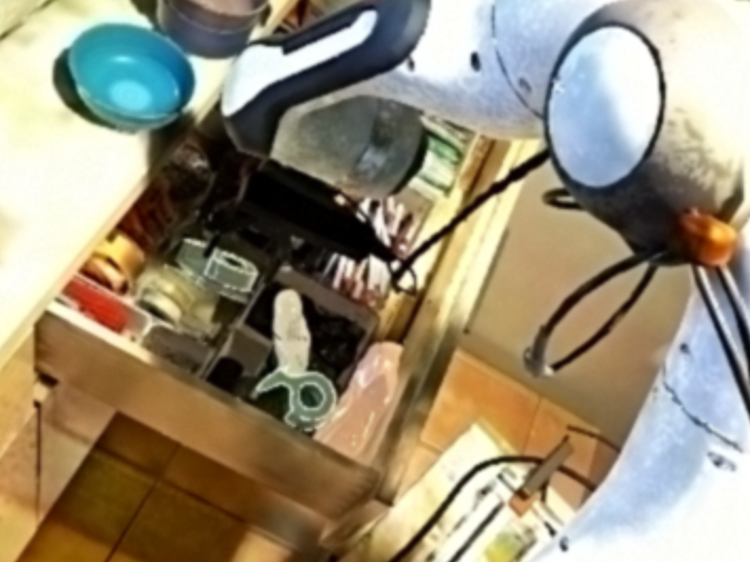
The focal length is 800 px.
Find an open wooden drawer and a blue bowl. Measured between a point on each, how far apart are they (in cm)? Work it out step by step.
Open wooden drawer: pixel (70, 358), depth ≈ 82.9 cm
Blue bowl: pixel (119, 77), depth ≈ 81.8 cm
Gap across the image ≈ 29.3 cm
Depth gap = 82.9 − 81.8 = 1.1 cm
Distance = √(gap across the image² + depth gap²) = √(29.3² + 1.1²) = 29.3 cm
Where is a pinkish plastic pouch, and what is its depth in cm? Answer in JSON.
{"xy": [372, 381], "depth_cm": 93.5}
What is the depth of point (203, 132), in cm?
108.0
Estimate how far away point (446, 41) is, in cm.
50.3
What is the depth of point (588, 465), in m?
2.03
